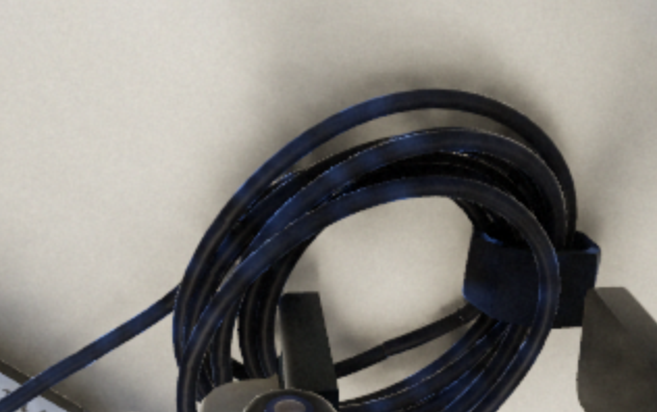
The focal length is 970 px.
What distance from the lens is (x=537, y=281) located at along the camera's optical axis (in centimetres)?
18.3

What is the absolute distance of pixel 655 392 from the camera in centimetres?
13.8

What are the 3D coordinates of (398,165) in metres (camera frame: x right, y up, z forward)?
(0.013, 0.007, 0.178)

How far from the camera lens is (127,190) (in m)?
0.201

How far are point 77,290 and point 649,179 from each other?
0.124 m

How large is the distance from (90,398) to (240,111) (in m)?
0.092

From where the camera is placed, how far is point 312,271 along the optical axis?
0.681 feet

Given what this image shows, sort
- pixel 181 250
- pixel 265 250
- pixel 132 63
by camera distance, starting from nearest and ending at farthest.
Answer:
pixel 265 250 → pixel 132 63 → pixel 181 250

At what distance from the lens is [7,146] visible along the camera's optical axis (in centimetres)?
19.9

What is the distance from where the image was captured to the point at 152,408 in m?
0.236

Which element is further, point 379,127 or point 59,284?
point 59,284

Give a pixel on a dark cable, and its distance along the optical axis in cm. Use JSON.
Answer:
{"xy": [63, 367], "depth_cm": 18.6}

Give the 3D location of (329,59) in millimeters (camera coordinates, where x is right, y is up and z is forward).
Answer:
(0, 27, 180)

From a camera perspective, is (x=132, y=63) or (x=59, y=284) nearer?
(x=132, y=63)

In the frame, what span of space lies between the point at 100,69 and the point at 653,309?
12.2 cm

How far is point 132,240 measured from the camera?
20.8cm

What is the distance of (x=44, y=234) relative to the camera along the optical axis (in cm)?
21.0

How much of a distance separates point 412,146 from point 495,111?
0.060 feet
